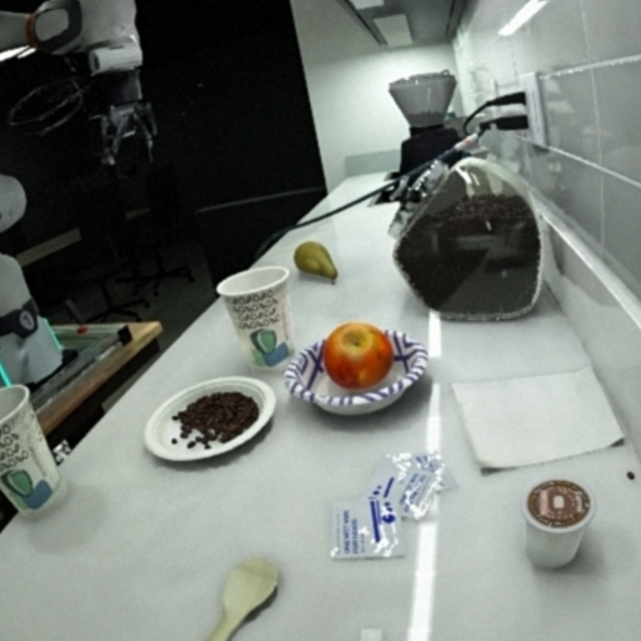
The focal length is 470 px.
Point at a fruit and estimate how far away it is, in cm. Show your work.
Location: (347, 353)
Opposite edges: (322, 356), (393, 356)
Size in pixels = 393 - 322 = 71 px
Actual size: about 7.4 cm
Depth = focal length * actual size / size in pixels = 470 * 7.4 / 71 = 49.0 cm
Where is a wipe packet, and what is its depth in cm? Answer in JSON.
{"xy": [416, 495], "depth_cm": 33.9}
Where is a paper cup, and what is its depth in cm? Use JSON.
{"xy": [22, 459], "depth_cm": 35.1}
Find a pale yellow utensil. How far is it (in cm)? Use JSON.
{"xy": [245, 598], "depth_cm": 27.4}
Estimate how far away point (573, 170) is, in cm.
49.2
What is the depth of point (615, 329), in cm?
36.8
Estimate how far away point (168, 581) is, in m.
0.30
